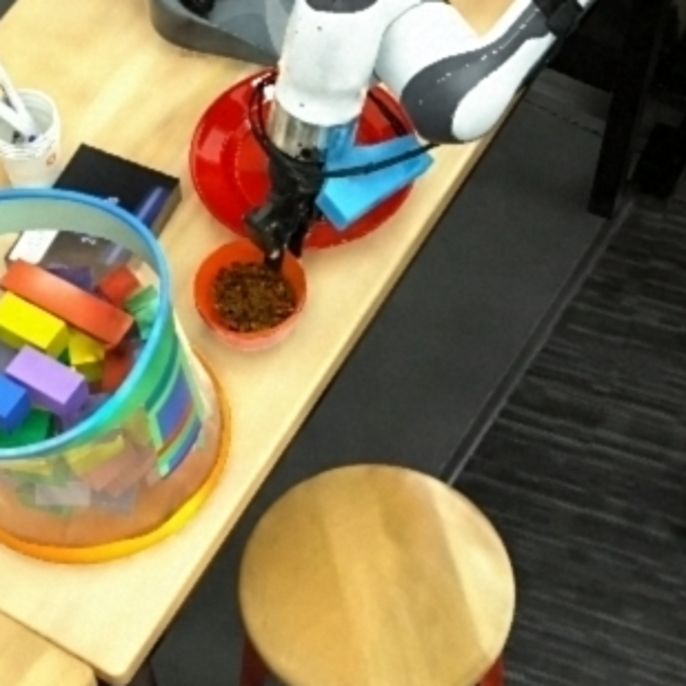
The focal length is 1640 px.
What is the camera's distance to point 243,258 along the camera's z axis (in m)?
1.780

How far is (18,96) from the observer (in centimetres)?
180.9

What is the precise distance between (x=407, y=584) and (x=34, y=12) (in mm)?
832

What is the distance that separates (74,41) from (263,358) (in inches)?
19.98

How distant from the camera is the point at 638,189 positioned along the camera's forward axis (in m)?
3.075

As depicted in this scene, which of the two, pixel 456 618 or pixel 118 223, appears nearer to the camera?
pixel 118 223

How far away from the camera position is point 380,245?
1830 mm

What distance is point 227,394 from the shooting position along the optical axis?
5.682ft

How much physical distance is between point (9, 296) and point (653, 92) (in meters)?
1.971

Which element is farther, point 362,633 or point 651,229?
point 651,229

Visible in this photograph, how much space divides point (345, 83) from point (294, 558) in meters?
0.667

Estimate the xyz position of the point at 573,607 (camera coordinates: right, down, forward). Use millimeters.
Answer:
(373, 429, 2678)

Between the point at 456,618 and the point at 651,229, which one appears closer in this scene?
the point at 456,618

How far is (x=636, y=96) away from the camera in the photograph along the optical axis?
9.162 feet

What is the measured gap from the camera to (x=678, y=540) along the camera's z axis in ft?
9.003

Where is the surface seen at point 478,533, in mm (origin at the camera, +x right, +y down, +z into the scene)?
(163, 231, 1989)

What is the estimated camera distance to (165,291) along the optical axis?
1.471m
